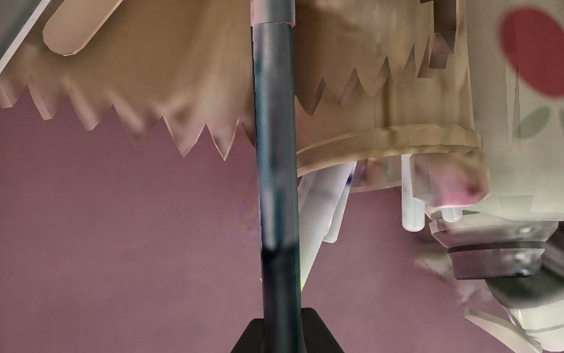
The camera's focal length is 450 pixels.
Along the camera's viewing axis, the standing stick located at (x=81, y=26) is 0.10m out.
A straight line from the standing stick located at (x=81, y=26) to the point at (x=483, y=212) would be 0.17m long.
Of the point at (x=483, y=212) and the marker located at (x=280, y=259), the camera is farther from the point at (x=483, y=212).
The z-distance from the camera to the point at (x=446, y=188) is 0.15m.
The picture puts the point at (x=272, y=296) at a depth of 0.11m.
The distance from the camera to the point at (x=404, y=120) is 0.14m.
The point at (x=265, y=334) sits 0.11m from the camera.
